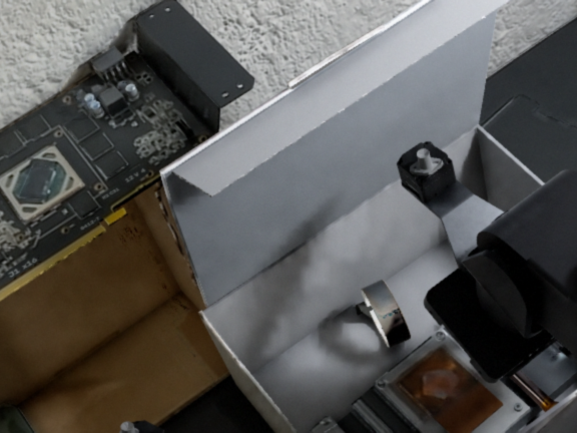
Q: What's the 3D distance the tape roll located at (382, 310) to the graphics card board located at (20, 181)?
A: 27.2 centimeters
Q: What's the 3D distance the spot at pixel (296, 284) to the spot at pixel (376, 162)?
A: 11.1 centimeters
Q: What's the 3D distance the spot at pixel (37, 332) to the spot at pixel (409, 277)?
A: 27.2 centimeters
